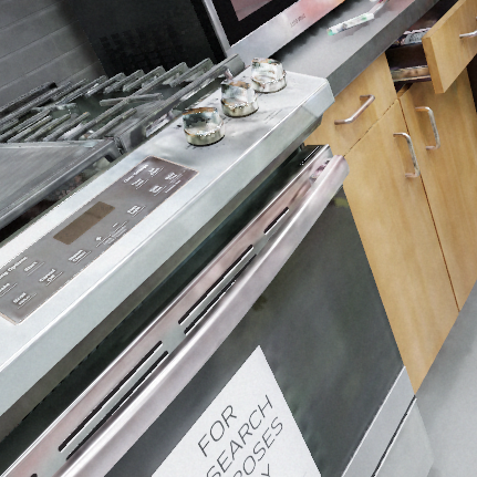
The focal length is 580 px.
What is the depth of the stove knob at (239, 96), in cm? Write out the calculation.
True span: about 4.7 cm
Opposite edges: (239, 80), (239, 118)
Span in pixels = 118 - 80 = 38 px
Depth = focal length * true span / span in pixels = 580 * 4.7 / 38 = 71.7 cm
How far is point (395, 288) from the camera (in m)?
1.20
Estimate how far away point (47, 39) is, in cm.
122.7
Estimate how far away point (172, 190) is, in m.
0.63
